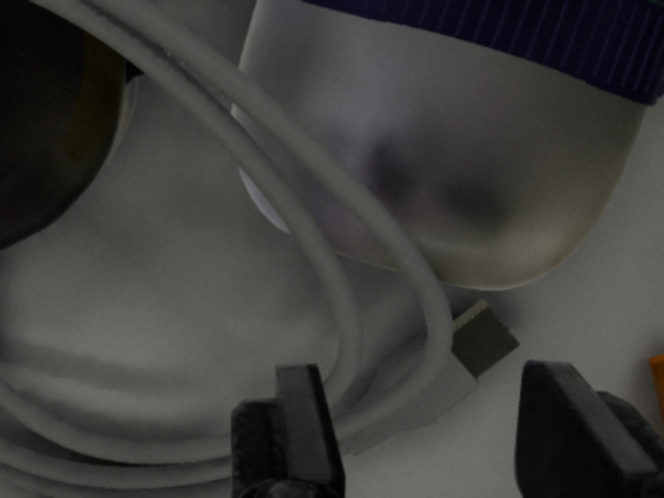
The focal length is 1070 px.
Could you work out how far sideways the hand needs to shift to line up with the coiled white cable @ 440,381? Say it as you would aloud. Right by seventeen millimetres.
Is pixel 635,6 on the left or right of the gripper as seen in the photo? Right.
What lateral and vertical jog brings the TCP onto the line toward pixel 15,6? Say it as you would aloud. Left by sixty-four millimetres, up by sixty millimetres.
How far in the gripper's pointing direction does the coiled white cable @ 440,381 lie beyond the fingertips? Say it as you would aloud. Fifty-six millimetres.
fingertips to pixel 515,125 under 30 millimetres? Nope.
